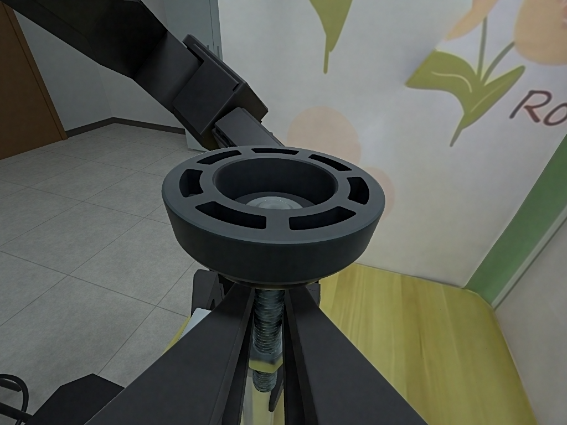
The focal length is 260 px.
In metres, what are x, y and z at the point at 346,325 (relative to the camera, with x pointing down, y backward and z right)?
(0.222, -0.516, 0.124)

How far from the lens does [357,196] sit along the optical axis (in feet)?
0.265

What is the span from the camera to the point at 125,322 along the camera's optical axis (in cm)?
128.5

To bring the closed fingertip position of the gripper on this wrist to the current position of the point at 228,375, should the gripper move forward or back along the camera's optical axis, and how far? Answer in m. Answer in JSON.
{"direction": "back", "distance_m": 0.056}

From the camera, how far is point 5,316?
4.210 feet

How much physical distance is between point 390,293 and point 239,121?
485mm

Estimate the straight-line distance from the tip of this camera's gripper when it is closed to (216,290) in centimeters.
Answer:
13.3

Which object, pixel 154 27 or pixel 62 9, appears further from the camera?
pixel 154 27

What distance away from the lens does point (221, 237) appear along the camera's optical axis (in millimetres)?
50

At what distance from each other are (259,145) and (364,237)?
0.056 metres

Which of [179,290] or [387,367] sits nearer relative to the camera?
[387,367]

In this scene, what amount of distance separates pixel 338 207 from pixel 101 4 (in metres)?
0.332

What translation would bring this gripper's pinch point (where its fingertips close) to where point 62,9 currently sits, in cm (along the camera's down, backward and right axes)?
(-20.8, -12.6, -19.3)

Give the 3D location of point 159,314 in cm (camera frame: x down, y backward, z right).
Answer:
(51.4, -133.2, -62.6)

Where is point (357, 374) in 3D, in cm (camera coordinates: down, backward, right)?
(3.1, -5.1, 1.4)

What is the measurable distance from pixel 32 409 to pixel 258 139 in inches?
54.84

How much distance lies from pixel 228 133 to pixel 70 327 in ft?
4.807

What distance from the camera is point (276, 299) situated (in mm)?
93

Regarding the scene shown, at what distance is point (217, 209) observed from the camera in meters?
0.061

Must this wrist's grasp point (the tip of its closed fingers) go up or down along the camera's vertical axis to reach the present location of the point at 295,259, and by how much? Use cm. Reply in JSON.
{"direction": "up", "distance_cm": 1.6}

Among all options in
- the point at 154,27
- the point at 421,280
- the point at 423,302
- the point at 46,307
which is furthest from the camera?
the point at 46,307

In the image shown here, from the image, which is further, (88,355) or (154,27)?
(88,355)

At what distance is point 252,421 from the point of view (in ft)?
0.705

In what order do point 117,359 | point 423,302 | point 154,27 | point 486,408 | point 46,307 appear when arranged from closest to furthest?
point 154,27, point 486,408, point 423,302, point 117,359, point 46,307

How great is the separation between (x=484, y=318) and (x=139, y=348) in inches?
51.29

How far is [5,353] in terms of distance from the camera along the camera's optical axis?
114.3cm

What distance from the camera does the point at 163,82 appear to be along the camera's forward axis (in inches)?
15.04
